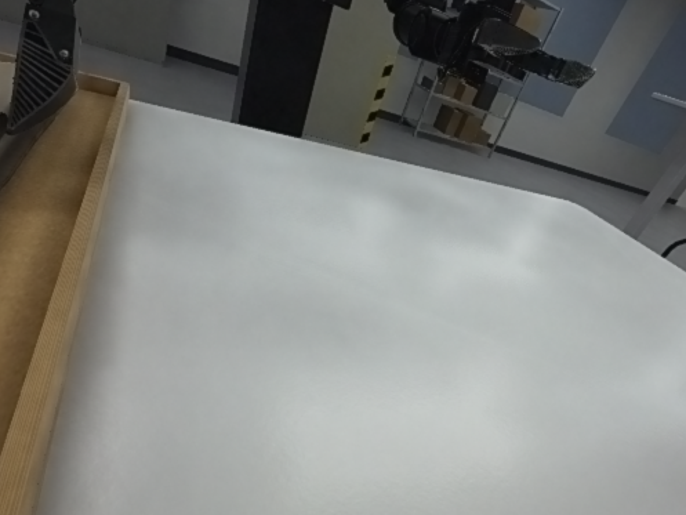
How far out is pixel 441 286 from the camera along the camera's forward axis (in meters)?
0.359

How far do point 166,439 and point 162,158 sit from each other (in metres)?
0.310

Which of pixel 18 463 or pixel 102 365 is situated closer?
pixel 18 463

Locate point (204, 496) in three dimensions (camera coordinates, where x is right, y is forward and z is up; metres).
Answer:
(-0.052, 0.159, -0.092)

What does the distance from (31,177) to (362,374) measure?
0.262m

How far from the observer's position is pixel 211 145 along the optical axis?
48.5 centimetres

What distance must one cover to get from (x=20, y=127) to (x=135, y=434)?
21.0 centimetres

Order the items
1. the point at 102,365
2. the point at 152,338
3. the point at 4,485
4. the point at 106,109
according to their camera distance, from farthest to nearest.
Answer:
the point at 106,109, the point at 152,338, the point at 102,365, the point at 4,485

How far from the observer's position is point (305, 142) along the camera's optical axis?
0.611 metres

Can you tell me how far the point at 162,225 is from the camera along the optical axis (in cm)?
31.4

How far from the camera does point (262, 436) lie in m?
0.187

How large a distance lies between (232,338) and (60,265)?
0.099 m

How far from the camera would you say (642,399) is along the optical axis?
29.8 cm

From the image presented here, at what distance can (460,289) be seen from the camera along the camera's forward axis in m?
0.365

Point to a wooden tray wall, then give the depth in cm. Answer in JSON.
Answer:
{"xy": [21, 474], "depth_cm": 12.9}

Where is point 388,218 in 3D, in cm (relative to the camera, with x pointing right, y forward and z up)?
(5.2, 45.8, 4.1)

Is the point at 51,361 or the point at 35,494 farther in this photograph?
the point at 51,361

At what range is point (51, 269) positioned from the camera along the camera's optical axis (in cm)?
23.1
